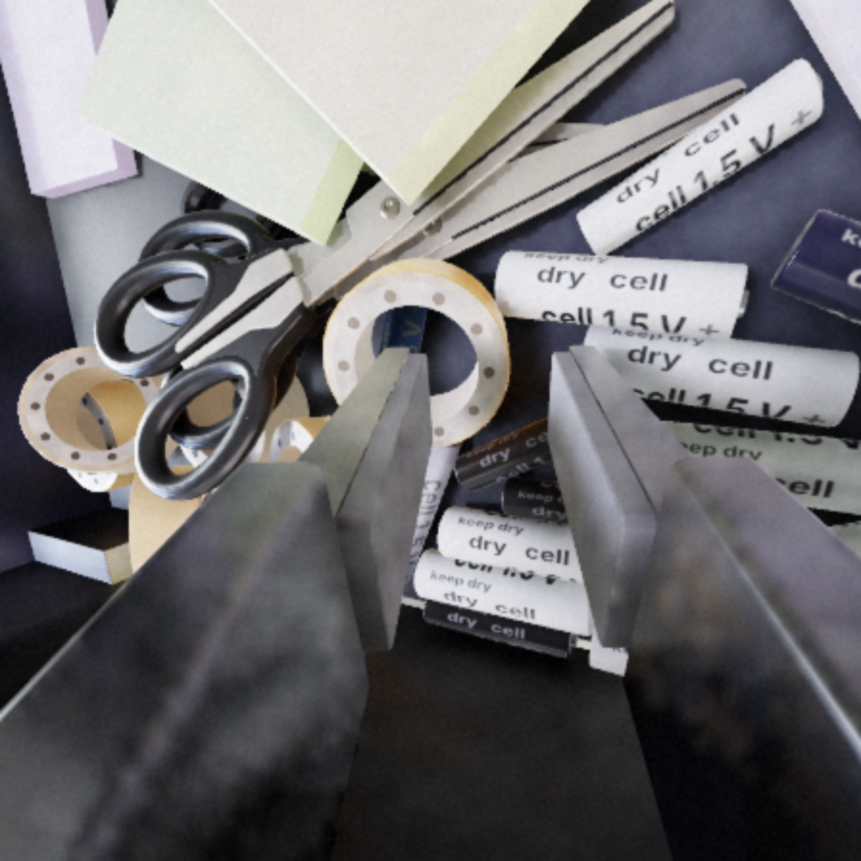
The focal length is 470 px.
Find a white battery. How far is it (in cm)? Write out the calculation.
Pixel: (615, 298)
Opposite edges: (496, 287), (747, 301)
Span in pixels = sqrt((747 - 496)^2 + (301 - 287)^2) = 251 px
True span ≈ 4.9 cm
Depth = focal length * true span / span in pixels = 470 * 4.9 / 251 = 9.2 cm
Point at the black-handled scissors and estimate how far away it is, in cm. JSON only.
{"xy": [254, 291], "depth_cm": 11.3}
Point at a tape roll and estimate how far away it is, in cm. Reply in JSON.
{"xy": [444, 291], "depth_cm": 9.5}
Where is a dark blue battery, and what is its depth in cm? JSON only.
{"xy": [829, 256], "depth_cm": 7.9}
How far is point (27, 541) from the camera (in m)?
0.182
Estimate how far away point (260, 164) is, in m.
0.103
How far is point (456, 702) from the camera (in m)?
0.112
